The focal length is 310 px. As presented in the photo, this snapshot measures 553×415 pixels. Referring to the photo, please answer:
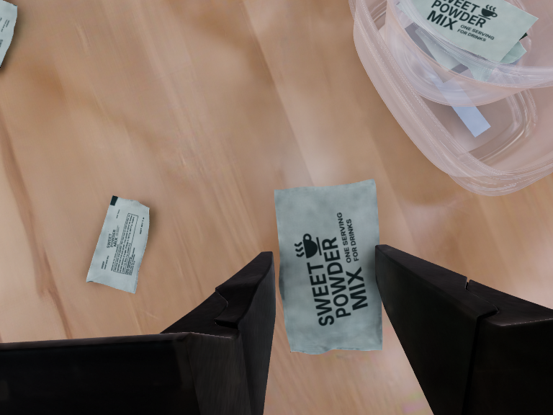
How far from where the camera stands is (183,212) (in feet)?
0.682

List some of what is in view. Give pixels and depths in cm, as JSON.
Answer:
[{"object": "sweetener packet", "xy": [331, 293], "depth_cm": 10.3}]

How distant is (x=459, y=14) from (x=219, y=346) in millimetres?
193

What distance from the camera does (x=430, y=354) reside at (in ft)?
0.237

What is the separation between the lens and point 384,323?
0.197 meters

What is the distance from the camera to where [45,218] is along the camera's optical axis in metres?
0.213

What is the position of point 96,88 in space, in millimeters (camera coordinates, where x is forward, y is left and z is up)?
(216, 126, 83)

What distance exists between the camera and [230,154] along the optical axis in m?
0.208

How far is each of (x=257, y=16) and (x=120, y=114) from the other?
0.380 feet

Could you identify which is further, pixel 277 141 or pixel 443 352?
pixel 277 141

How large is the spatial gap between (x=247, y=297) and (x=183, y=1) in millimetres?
227

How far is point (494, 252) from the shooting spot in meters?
0.195

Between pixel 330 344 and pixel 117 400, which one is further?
pixel 330 344

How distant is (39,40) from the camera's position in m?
0.221

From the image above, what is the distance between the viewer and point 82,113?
21.6 centimetres

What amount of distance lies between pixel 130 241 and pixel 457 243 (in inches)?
8.36

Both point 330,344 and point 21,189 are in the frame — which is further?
point 21,189

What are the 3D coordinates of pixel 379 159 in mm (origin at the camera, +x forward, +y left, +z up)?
(202, -67, 31)
